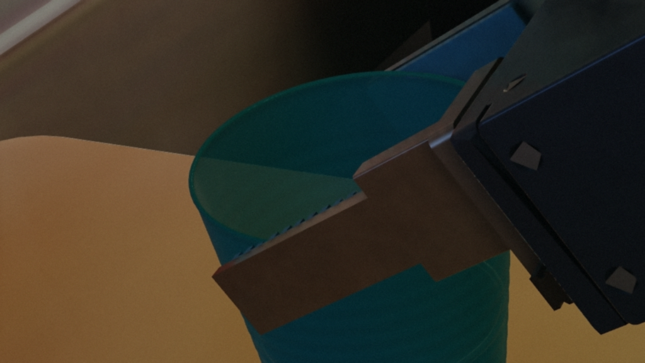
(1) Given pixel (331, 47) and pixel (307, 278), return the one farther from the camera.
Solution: Pixel (331, 47)
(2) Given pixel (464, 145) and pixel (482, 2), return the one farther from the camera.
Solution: Pixel (482, 2)
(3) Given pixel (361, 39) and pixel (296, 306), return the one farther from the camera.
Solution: Pixel (361, 39)
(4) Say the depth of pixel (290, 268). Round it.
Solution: 35 cm
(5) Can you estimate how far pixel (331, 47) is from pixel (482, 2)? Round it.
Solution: 11 cm
